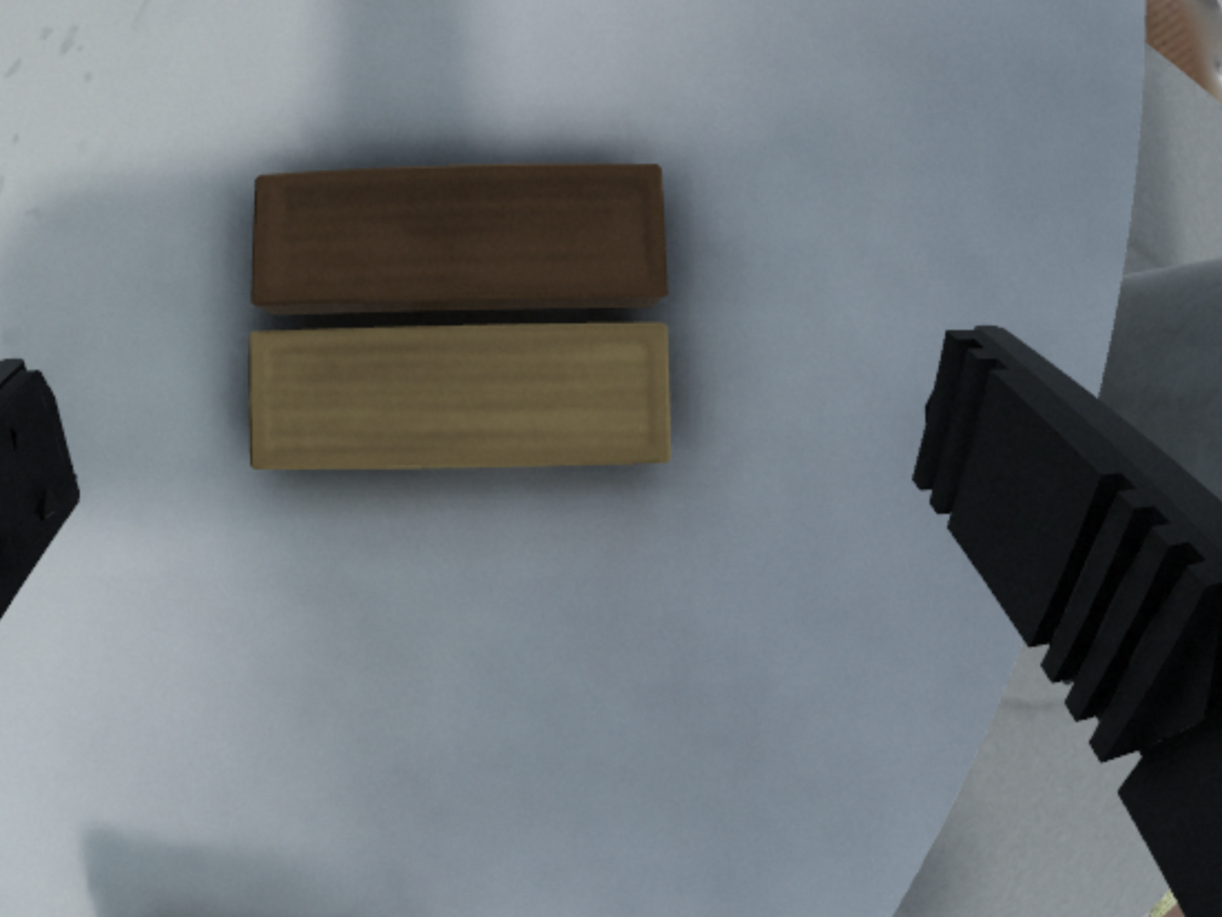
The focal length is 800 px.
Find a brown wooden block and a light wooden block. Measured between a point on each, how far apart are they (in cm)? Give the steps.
Brown wooden block: at (379, 233), depth ~ 12.3 cm
Light wooden block: at (510, 415), depth ~ 12.2 cm
Difference across the image ~ 3.5 cm
Depth difference = 12.3 - 12.2 = 0.1 cm
Distance = sqrt(difference across the image**2 + depth difference**2) = sqrt(3.5**2 + 0.1**2) = 3.5 cm
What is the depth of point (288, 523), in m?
0.135
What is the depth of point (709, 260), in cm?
13.7
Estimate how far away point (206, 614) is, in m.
0.134
